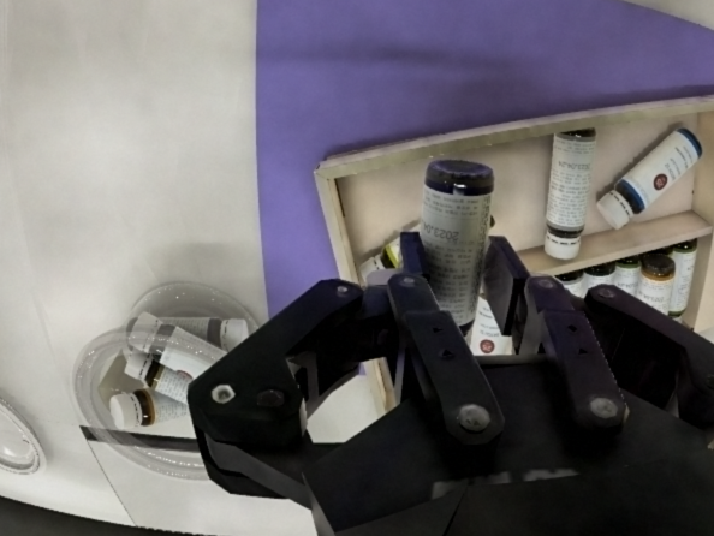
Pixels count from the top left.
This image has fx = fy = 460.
**Is the gripper more to the left than the white vial at [567, 143] is? Answer in JSON.**
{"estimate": true}

**To aim at the white vial at [567, 143], must I shift up or down in what my camera sees? Answer in JSON.**
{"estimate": "up"}

**How far is the white vial at [567, 143] from where the picture was taken? In cm, please. A rough figure will do. Answer in JSON.**
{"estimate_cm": 23}

